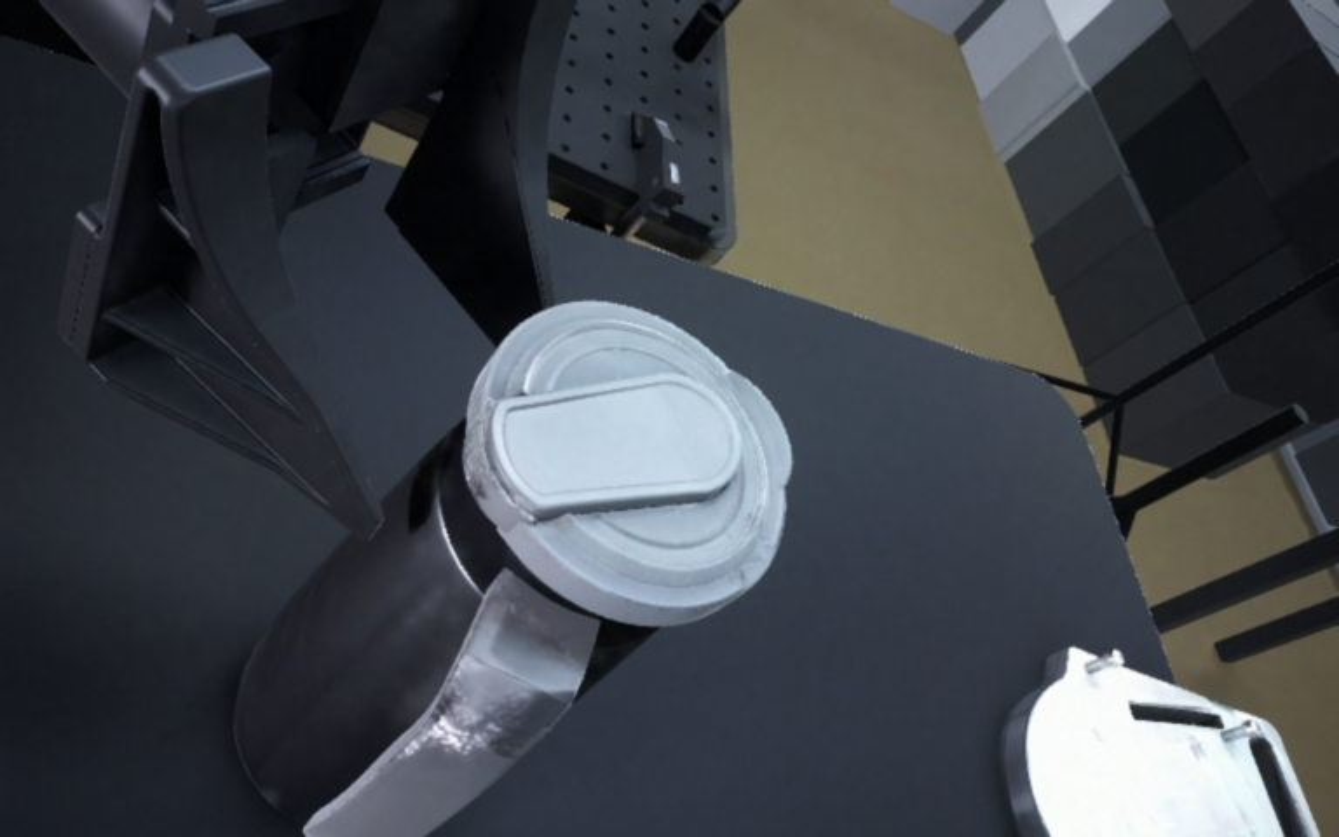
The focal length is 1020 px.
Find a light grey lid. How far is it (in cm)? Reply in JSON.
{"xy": [581, 424], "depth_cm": 24.0}
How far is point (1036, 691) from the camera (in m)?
0.63
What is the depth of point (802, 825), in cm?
50.5
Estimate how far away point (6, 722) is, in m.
0.35
